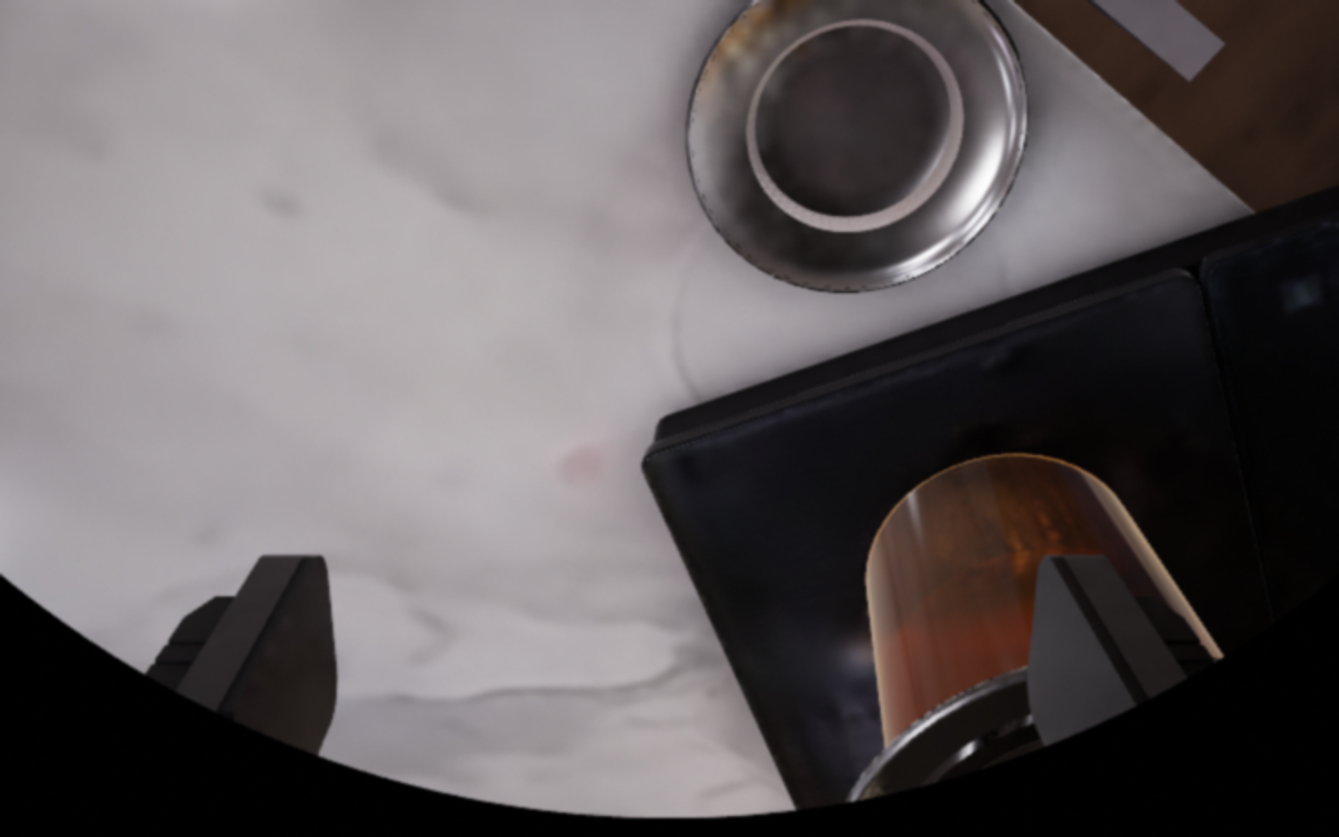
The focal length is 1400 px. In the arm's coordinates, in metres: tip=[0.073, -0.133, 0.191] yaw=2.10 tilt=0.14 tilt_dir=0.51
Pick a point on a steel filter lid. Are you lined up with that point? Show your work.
Steel filter lid: at (839, 166)
Spot straight below the gripper: (677, 197)
Offset right in the image ≈ 0.035 m
Offset up in the image ≈ 0.007 m
Image right, in the arm's axes = (cos(yaw), sin(yaw)) = (cos(2.10), sin(2.10)) = (-0.505, 0.863)
Image up, in the arm's axes = (-sin(yaw), cos(yaw)) = (-0.863, -0.505)
Move = offset right * image right + offset up * image up = 0.035 * (-0.505, 0.863) + 0.007 * (-0.863, -0.505) = (-0.024, 0.027) m
Target = tip + move = (0.073, -0.133) + (-0.024, 0.027) = (0.049, -0.106) m
Length of the move = sqrt((-0.024)^2 + 0.027^2) = 0.036 m
Lined up (within 0.02 m)? 0.036 >= 0.02, so no
